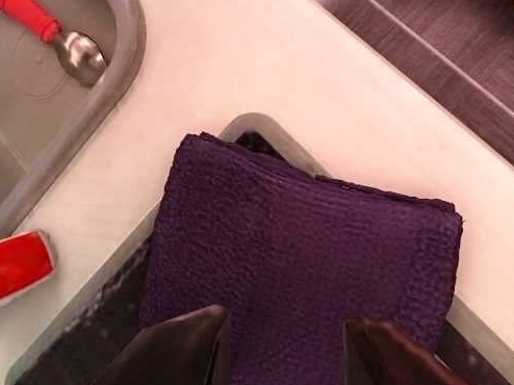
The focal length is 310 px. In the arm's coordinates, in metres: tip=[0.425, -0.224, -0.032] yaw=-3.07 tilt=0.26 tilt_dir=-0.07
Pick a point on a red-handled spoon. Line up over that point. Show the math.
Red-handled spoon: pixel (76, 44)
Going straight down, the gripper lands at: (308, 291)
Error right in the image ≈ -0.171 m
Error up in the image ≈ 0.128 m
Image right, in the arm's axes = (cos(yaw), sin(yaw)) = (cos(-3.07), sin(-3.07)) = (-0.997, -0.072)
Image up, in the arm's axes = (-sin(yaw), cos(yaw)) = (0.072, -0.997)
Move = error right × image right + error up × image up = -0.171 × (-0.997, -0.072) + 0.128 × (0.072, -0.997) = (0.180, -0.115) m
Goal = tip + move = (0.425, -0.224) + (0.180, -0.115) = (0.605, -0.339) m
Length of the move = √(0.180² + (-0.115)²) = 0.214 m
Lined up already (within 0.02 m)? 0.214 ≥ 0.02, so no
